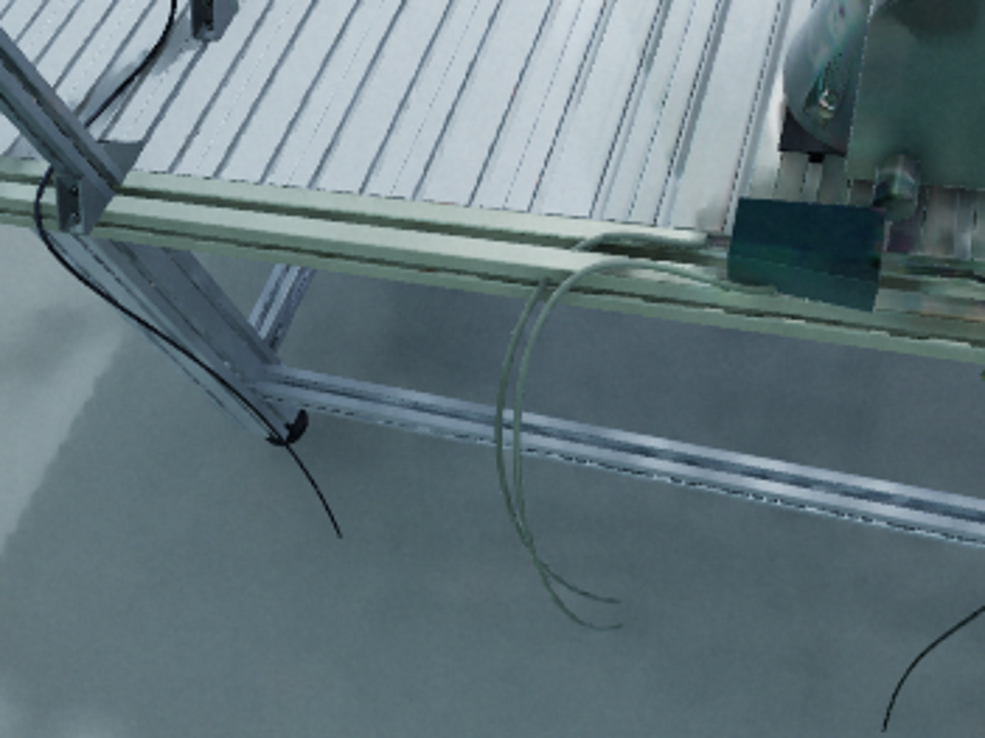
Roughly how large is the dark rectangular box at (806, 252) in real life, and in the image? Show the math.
Physical size ≈ 8.4 cm
Opposite edges: (729, 244), (880, 261)
Size in pixels = √((880 - 729)² + (261 - 244)²) = 152 px
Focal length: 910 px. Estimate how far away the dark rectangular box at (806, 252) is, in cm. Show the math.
Depth = focal length × physical size / size in pixels = 910 × 8.4 / 152 = 50.3 cm
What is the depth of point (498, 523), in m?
1.327
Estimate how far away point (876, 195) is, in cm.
54.4
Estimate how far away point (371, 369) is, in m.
1.519
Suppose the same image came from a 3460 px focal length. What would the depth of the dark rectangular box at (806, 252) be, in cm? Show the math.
Depth = focal length × physical size / size in pixels = 3460 × 8.4 / 152 = 191.2 cm
